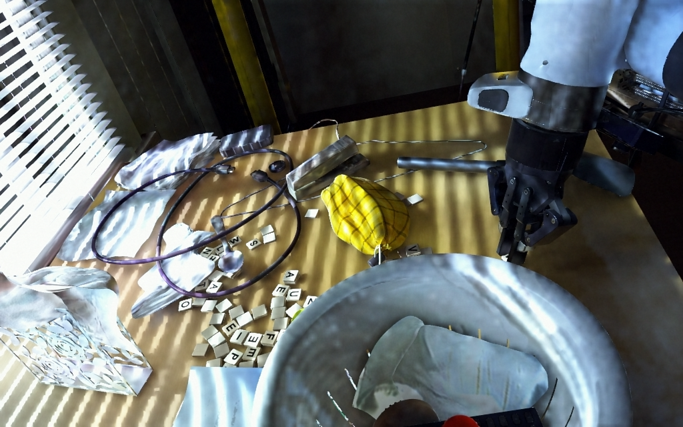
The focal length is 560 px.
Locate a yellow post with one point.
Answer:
(243, 49)

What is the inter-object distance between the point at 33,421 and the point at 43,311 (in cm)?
19.5

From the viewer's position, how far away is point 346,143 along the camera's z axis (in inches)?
35.98

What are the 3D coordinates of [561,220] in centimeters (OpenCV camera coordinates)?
(22.8, 0.7, 58.1)

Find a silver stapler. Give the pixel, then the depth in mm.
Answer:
(311, 177), 904 mm

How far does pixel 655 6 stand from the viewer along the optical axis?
0.500 meters

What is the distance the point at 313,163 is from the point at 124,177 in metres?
0.420

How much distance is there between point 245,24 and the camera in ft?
4.461

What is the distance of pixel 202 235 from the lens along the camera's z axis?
33.95 inches

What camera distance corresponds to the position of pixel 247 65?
140.0 cm

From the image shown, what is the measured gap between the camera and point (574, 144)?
56.7cm

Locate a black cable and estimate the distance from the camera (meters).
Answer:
(226, 169), 1.022 meters

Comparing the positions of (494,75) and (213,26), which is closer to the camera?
(494,75)

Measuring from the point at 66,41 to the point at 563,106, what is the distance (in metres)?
0.976

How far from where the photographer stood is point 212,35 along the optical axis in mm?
1942

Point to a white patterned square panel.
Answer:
(129,377)

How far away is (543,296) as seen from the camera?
0.444 metres

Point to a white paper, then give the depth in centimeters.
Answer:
(133, 179), 109.0 centimeters

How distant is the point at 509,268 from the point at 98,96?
1.013 metres

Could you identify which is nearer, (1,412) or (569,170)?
(569,170)

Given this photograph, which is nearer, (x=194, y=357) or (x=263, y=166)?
(x=194, y=357)

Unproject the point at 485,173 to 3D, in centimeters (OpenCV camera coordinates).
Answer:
(21.8, -6.0, 85.0)
